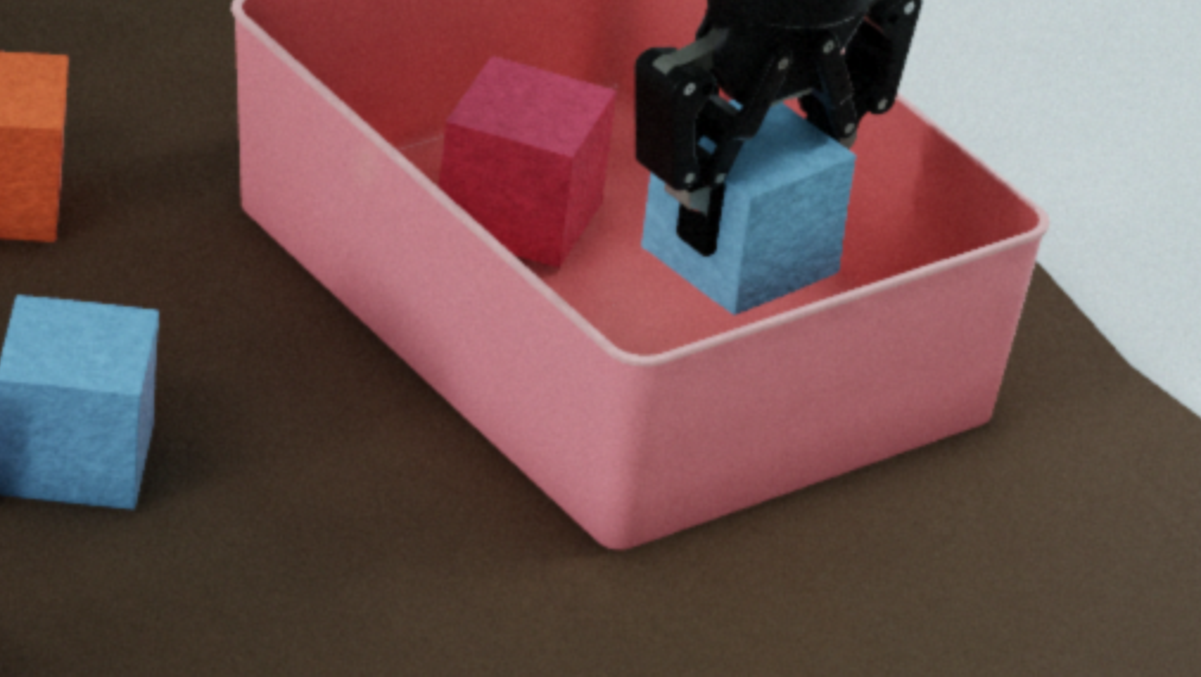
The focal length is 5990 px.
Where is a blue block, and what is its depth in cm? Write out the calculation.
Location: (89, 395)
Opposite edges: (63, 500), (84, 301)
Size in the image = √((84 - 63)² + (500 - 301)²) = 200 px
Real size ≈ 8.6 cm
Distance = focal length · real size / size in the image = 5990 · 8.6 / 200 = 257.6 cm
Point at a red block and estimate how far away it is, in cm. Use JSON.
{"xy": [542, 188], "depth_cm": 270.5}
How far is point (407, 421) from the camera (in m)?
2.625
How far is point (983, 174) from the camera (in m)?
2.649
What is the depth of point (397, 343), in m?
2.661
